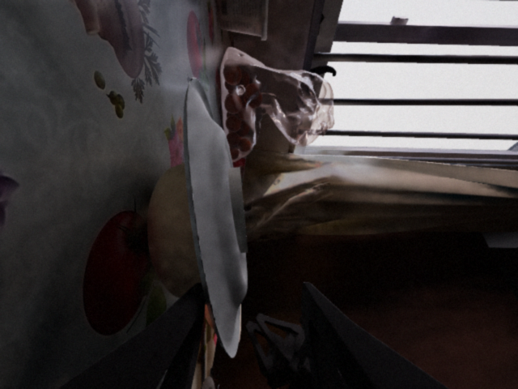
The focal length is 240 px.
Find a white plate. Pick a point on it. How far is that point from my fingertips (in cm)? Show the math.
Where the fingertips would meet: pixel (253, 293), depth ≈ 10.7 cm
White plate: pixel (216, 189), depth ≈ 11.8 cm
Forward = object depth - fingertip depth = 11.8 - 10.7 = 1.1 cm
Right of the fingertips ≈ -1.8 cm
Down from the fingertips ≈ -4.7 cm
Distance = sqrt(forward^2 + right^2 + down^2) = sqrt(1.1^2 + (-1.8)^2 + (-4.7)^2) = 5.2 cm
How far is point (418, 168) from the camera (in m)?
0.934
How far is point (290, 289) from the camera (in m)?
1.159
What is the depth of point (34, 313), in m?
0.086
